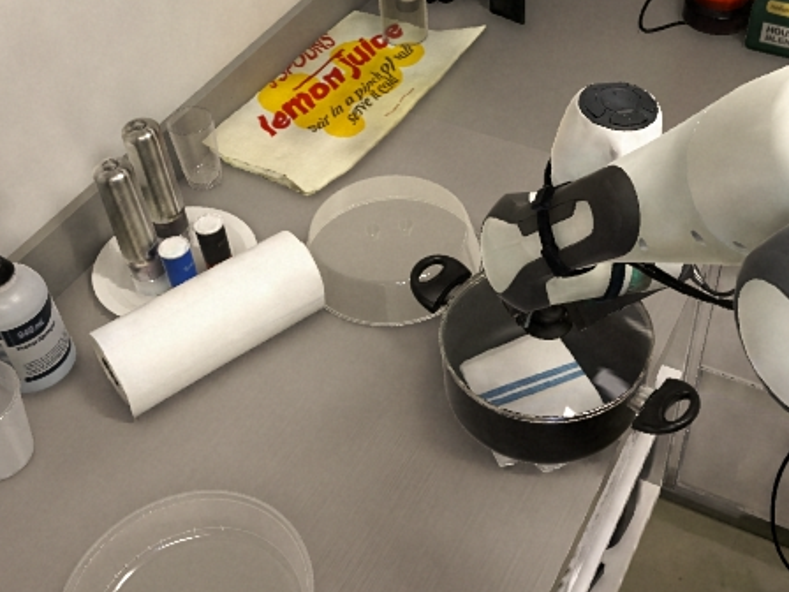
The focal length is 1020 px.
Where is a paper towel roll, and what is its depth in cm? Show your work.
Pixel: (275, 300)
Endpoints: (109, 377), (313, 258)
Apparent size = √((313 − 109)² + (377 − 258)²) = 236 px
True size ≈ 28.6 cm
Depth = focal length × true size / apparent size = 1020 × 28.6 / 236 = 123.6 cm
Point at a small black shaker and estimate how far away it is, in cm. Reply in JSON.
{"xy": [217, 254], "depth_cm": 139.2}
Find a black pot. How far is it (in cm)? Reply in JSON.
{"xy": [569, 436], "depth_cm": 111.8}
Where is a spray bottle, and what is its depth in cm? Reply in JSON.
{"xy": [16, 295], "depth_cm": 120.8}
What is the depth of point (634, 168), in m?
0.670
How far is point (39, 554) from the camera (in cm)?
113.4
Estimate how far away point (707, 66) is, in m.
1.757
